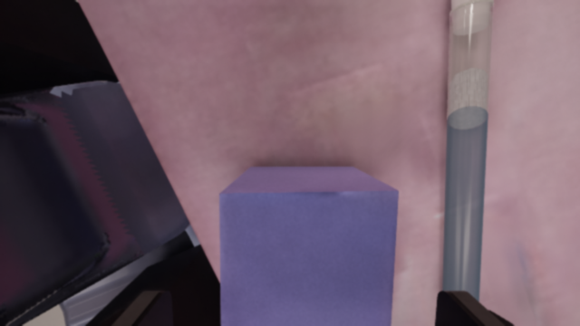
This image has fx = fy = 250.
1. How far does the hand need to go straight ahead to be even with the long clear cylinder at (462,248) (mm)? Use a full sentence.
Only counting the approach direction, the long clear cylinder at (462,248) is forward of the fingertip plane by 63 mm.
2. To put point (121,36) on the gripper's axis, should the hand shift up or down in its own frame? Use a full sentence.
To aim directly at point (121,36), the end effector must shift, in its own frame, up.
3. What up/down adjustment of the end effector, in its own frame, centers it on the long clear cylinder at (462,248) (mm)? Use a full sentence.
The up/down move of the end effector in its own frame that lines it up with the long clear cylinder at (462,248) is 11 mm down.
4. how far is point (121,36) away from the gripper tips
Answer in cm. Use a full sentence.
From the fingertips, the distance to point (121,36) comes to 18.0 cm.
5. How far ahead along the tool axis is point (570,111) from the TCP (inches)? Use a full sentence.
Depth-wise, along the approach, point (570,111) lies in front of the fingers by 3.2 in.
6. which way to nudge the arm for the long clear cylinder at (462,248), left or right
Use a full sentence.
With the gripper as reference, the long clear cylinder at (462,248) sits to the right.
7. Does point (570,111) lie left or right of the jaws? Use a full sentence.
To reach point (570,111), the hand has to go right.
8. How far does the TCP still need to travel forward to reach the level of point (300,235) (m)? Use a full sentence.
Only counting the approach direction, point (300,235) is forward of the fingertip plane by 0.012 m.
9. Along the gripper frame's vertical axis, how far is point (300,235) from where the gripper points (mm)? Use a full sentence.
In the gripper's frame, the vertical correction needed to align with point (300,235) is 19 mm up.
